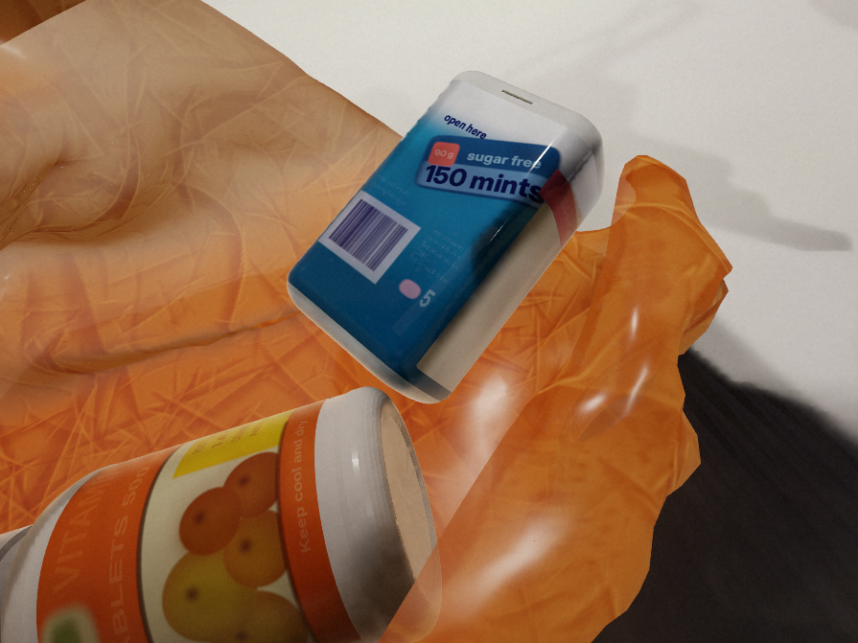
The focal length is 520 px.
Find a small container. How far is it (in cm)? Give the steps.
Location: (420, 286)
Edges: (350, 354), (562, 106)
Size in pixels = sqrt((562 - 350)^2 + (354 - 106)^2) = 326 px
Actual size: about 9.1 cm
Depth = focal length * actual size / size in pixels = 520 * 9.1 / 326 = 14.5 cm
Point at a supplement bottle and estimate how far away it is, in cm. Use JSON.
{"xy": [276, 571], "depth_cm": 9.2}
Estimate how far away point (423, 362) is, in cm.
13.5
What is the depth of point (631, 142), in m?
0.23
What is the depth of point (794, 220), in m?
0.19
